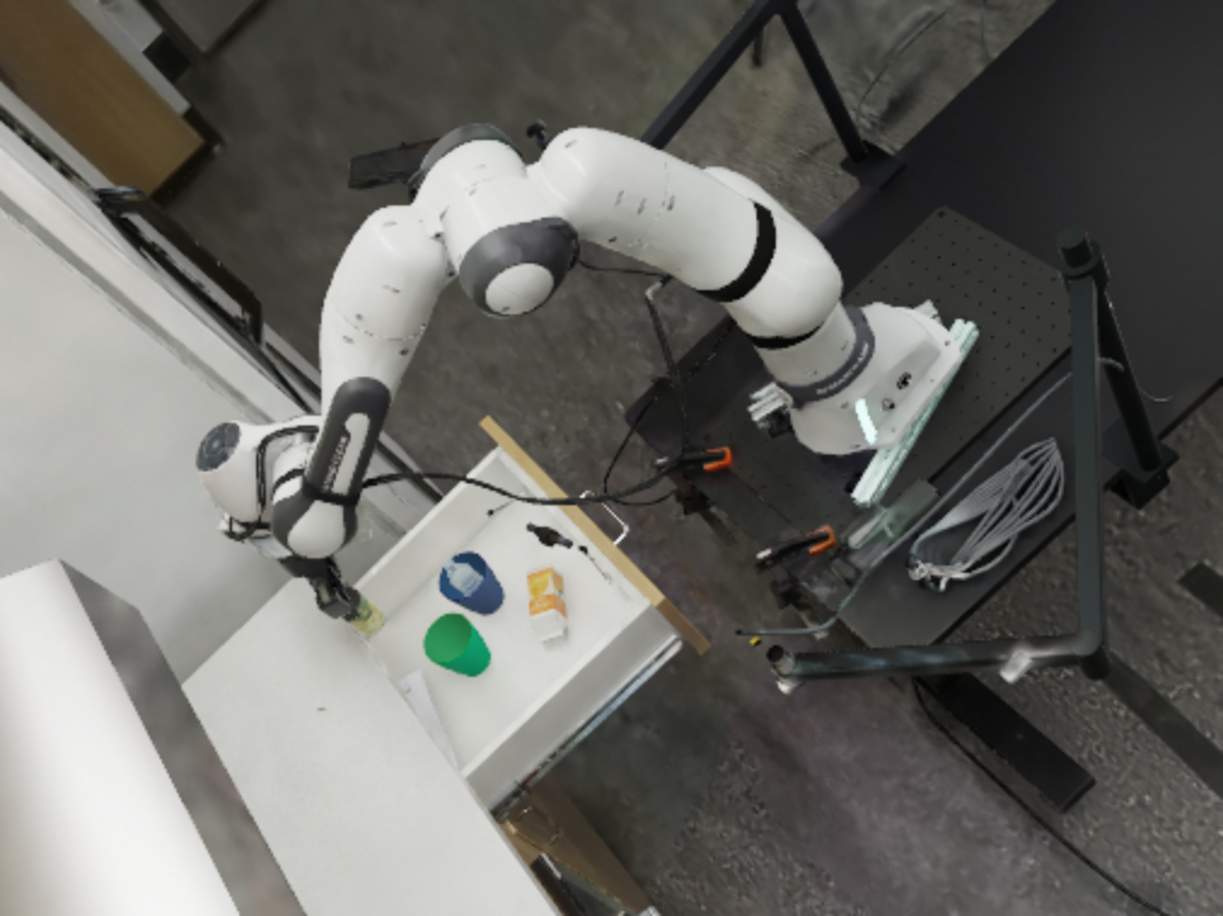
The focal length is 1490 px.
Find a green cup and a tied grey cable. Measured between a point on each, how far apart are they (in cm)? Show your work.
Green cup: at (453, 634), depth ≈ 212.5 cm
Tied grey cable: at (1004, 489), depth ≈ 177.8 cm
Difference across the image ≈ 68.1 cm
Depth difference = 212.5 - 177.8 = 34.7 cm
Distance = √(difference across the image² + depth difference²) = √(68.1² + 34.7²) = 76.4 cm
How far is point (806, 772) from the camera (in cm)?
257.5
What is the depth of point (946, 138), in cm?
208.8
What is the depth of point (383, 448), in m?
2.678
